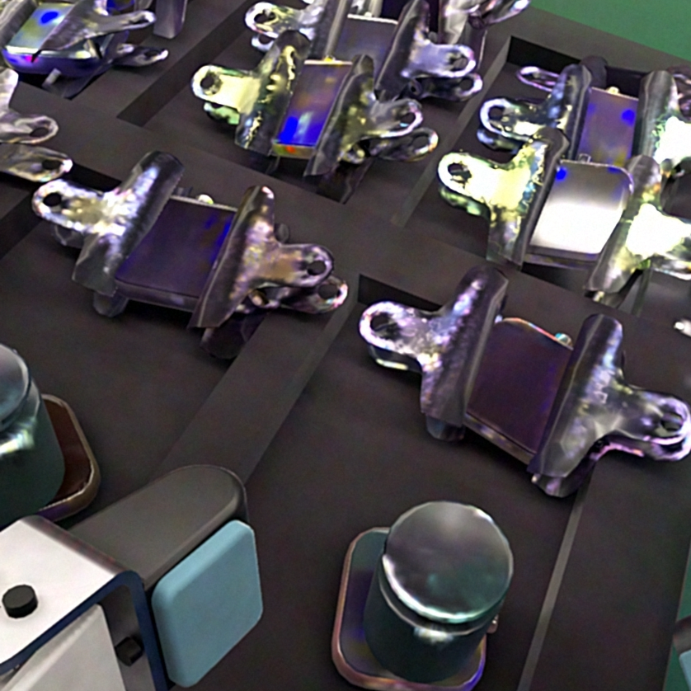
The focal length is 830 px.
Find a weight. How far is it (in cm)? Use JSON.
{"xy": [468, 575], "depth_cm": 18.0}
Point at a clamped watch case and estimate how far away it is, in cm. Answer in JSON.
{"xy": [68, 49], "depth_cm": 32.3}
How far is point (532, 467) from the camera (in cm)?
24.3
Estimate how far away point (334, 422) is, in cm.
26.1
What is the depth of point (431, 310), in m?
0.283
